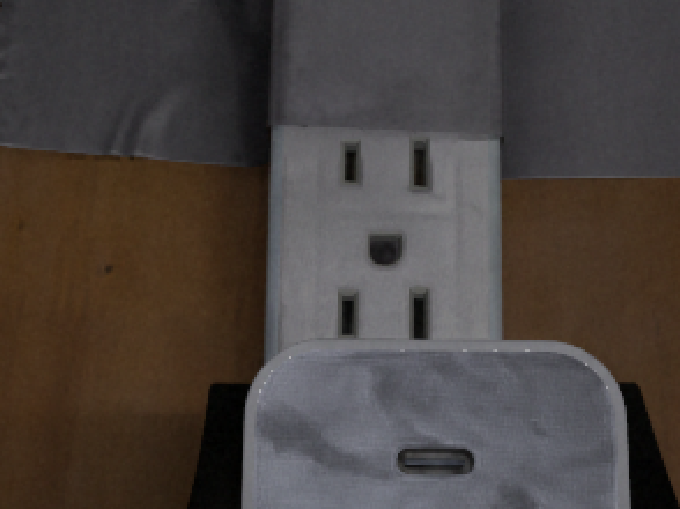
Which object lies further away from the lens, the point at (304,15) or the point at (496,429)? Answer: Probably the point at (304,15).
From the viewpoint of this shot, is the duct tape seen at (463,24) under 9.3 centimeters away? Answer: no
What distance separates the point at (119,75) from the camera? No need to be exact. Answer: Looks like 26 centimeters.
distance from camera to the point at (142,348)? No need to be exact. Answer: Maybe 24 centimeters.
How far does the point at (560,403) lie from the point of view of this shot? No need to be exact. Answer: Close to 13 centimeters.
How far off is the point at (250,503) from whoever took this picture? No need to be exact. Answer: About 13 centimeters.
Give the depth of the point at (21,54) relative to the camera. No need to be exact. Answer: I'd say 26 centimeters.
